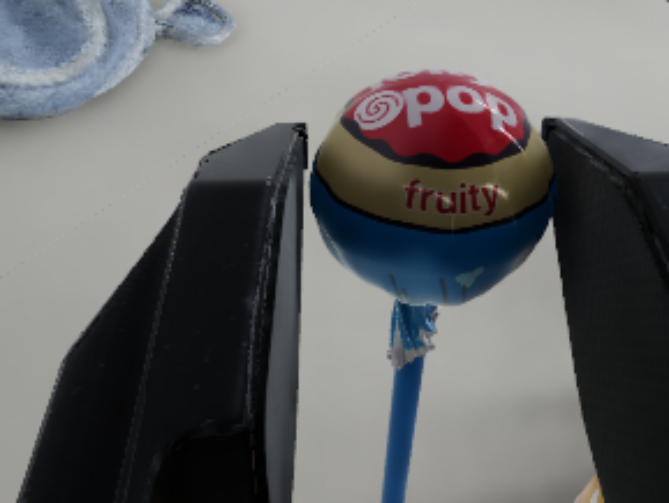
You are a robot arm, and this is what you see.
Input: depth from camera for the spot at (549, 137)
(A) 34.0 cm (B) 10.0 cm (C) 18.5 cm
Output: (B) 10.0 cm
Input: Please give distance of the spot at (640, 290) from the blue lollipop at (436, 209).
(A) 2.3 cm (B) 6.8 cm (C) 3.9 cm (D) 11.7 cm
Output: (A) 2.3 cm
Input: Which sits in front relative to the camera, the blue lollipop at (436, 209) or the spot at (59, 42)?
(A) the blue lollipop at (436, 209) (B) the spot at (59, 42)
Output: (A) the blue lollipop at (436, 209)
Input: The spot at (640, 290) is how far from the camera?
(A) 7.0 cm (B) 3.9 cm
Output: (A) 7.0 cm
